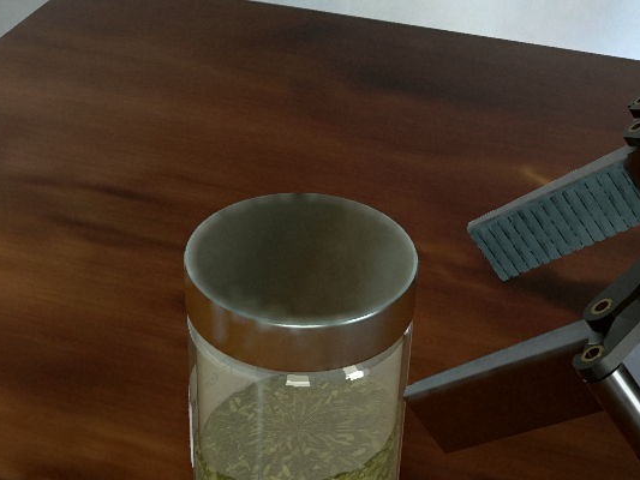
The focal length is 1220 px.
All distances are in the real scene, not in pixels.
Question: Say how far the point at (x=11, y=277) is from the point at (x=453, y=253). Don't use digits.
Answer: twenty-two centimetres

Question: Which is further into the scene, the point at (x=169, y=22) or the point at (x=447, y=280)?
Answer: the point at (x=169, y=22)

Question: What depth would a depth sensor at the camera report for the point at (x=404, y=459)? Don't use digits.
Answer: forty-eight centimetres

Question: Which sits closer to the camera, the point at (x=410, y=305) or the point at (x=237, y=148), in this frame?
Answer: the point at (x=410, y=305)

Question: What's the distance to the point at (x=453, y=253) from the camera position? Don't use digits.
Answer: sixty centimetres

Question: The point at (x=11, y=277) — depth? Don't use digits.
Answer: fifty-eight centimetres

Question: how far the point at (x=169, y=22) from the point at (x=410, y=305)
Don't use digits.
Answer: forty-eight centimetres

